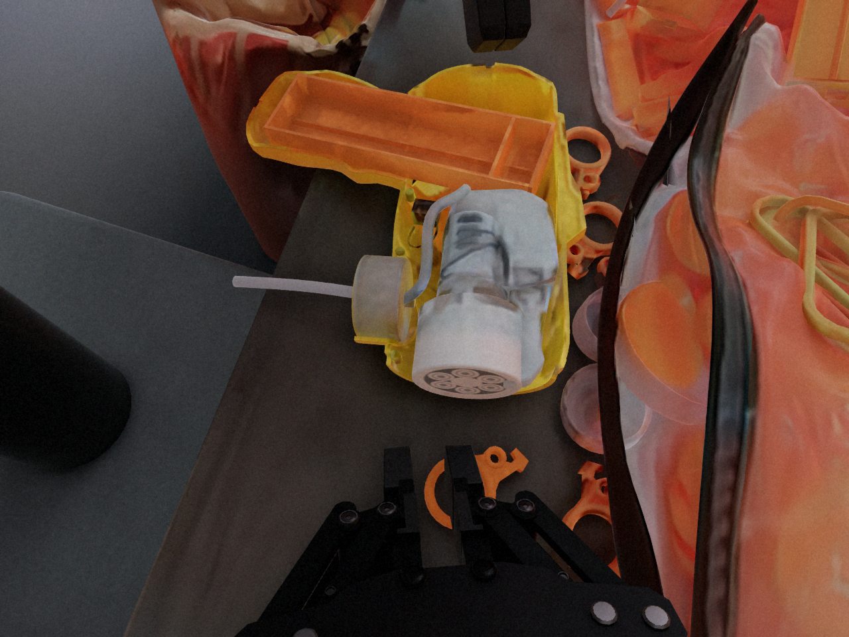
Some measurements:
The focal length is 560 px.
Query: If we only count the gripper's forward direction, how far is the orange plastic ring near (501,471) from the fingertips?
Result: 0.6 cm.
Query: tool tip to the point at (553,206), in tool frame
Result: 5.4 cm right, then 6.4 cm up, then 6.4 cm forward.
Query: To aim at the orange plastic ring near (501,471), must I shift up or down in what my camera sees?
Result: Down.
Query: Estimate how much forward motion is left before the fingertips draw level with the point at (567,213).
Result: 4.8 cm.
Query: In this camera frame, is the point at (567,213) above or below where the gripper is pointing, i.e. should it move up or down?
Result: Up.
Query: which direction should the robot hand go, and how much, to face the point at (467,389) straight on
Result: 1.5 cm right, then 1.6 cm up.
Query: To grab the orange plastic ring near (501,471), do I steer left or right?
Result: Right.
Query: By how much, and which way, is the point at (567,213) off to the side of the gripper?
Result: 5.4 cm right.
